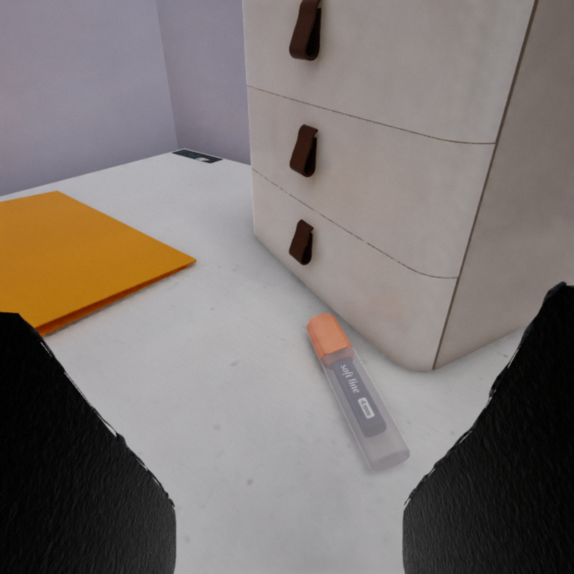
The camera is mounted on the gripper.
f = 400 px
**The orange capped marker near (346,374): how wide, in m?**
about 0.024 m

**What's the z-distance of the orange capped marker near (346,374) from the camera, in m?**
about 0.253 m

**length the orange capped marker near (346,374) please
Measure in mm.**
about 80 mm

